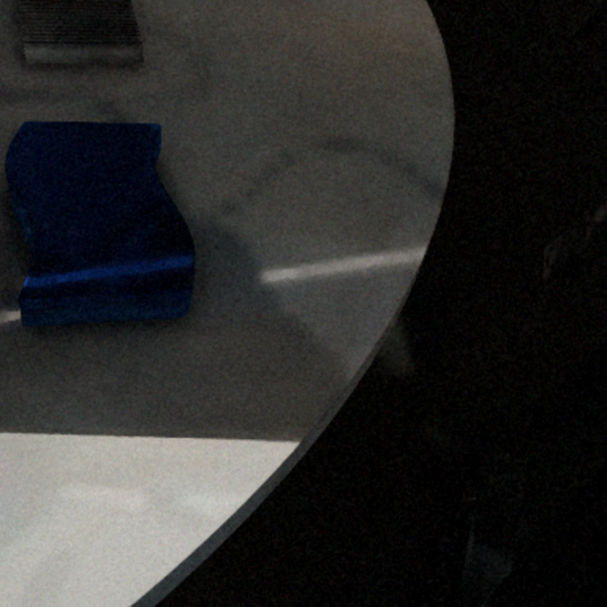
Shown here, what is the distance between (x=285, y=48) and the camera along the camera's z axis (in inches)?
18.47

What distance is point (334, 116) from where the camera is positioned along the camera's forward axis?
0.430 meters

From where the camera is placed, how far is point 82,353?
30.2 cm

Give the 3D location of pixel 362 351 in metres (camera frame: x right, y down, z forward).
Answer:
(0.025, 0.020, 0.323)

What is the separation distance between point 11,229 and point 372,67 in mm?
244

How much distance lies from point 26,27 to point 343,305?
9.44 inches

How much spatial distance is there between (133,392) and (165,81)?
8.08 inches

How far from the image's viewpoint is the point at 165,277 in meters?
0.310

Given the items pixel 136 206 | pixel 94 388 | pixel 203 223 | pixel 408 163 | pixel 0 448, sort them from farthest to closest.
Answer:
pixel 408 163
pixel 203 223
pixel 136 206
pixel 94 388
pixel 0 448

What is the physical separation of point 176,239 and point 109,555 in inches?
5.07

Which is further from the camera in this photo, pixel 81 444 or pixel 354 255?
pixel 354 255

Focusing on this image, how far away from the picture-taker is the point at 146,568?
9.94 inches

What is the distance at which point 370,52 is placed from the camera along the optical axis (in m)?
0.482

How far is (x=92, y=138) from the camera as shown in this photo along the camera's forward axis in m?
0.359

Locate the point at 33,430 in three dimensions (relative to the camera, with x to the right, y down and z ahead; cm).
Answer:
(-9.4, 4.4, 27.8)

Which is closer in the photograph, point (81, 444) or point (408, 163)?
point (81, 444)

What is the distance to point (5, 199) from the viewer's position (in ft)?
1.145

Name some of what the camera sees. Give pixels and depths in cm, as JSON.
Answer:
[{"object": "blue sponge", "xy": [113, 195], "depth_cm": 33.6}, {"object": "heat sink", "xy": [81, 30], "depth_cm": 42.6}]
